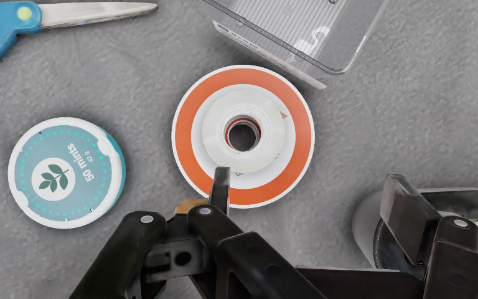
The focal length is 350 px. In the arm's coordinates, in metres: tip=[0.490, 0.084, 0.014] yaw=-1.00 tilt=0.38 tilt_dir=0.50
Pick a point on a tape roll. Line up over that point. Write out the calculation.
Tape roll: pixel (229, 109)
Spot straight below the gripper: (281, 173)
Error right in the picture ≈ -0.038 m
Error up in the picture ≈ 0.040 m
Picture right, in the arm's axes = (cos(yaw), sin(yaw)) = (cos(-1.00), sin(-1.00)) = (0.540, -0.841)
Picture up, in the arm's axes = (-sin(yaw), cos(yaw)) = (0.841, 0.540)
Move = error right × picture right + error up × picture up = -0.038 × (0.540, -0.841) + 0.040 × (0.841, 0.540) = (0.013, 0.054) m
Target = tip + move = (0.490, 0.084) + (0.013, 0.054) = (0.503, 0.138) m
Distance to move = √(0.013² + 0.054²) = 0.056 m
Already lined up (within 0.02 m)? 0.056 ≥ 0.02, so no
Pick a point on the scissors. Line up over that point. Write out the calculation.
Scissors: pixel (58, 14)
Spot straight below the gripper: (281, 173)
Error right in the picture ≈ -0.167 m
Error up in the picture ≈ 0.108 m
Picture right, in the arm's axes = (cos(yaw), sin(yaw)) = (cos(-1.00), sin(-1.00)) = (0.540, -0.841)
Picture up, in the arm's axes = (-sin(yaw), cos(yaw)) = (0.841, 0.540)
Move = error right × picture right + error up × picture up = -0.167 × (0.540, -0.841) + 0.108 × (0.841, 0.540) = (0.001, 0.199) m
Target = tip + move = (0.490, 0.084) + (0.001, 0.199) = (0.491, 0.283) m
Distance to move = √(0.001² + 0.199²) = 0.199 m
Already lined up (within 0.02 m)? 0.199 ≥ 0.02, so no
